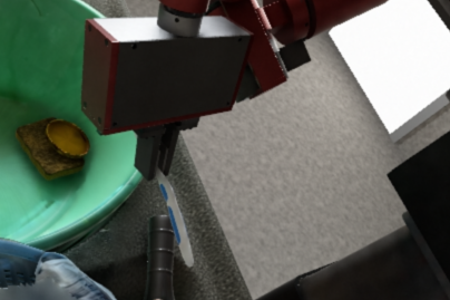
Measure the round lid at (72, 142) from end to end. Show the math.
Actual span ≈ 7.8 cm
Endpoints: (47, 126), (87, 152)
Span in pixels = √((87 - 47)² + (152 - 126)²) = 48 px
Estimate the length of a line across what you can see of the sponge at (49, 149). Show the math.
Actual span ≈ 10.7 cm
Endpoints: (32, 123), (67, 175)
Span in pixels = √((67 - 32)² + (175 - 123)²) = 63 px
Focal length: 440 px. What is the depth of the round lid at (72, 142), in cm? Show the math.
Distance = focal length · actual span / span in pixels = 440 · 7.8 / 48 = 71.5 cm
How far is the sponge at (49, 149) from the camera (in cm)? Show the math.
Distance = focal length · actual span / span in pixels = 440 · 10.7 / 63 = 74.7 cm
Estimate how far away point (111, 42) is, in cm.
32.0
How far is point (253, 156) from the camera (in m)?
1.996
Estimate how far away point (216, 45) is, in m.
0.387
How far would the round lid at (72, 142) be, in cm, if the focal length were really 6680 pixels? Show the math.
Distance = focal length · actual span / span in pixels = 6680 · 7.8 / 48 = 1085.5 cm
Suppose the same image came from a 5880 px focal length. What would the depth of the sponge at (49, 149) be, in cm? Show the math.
Distance = focal length · actual span / span in pixels = 5880 · 10.7 / 63 = 998.7 cm
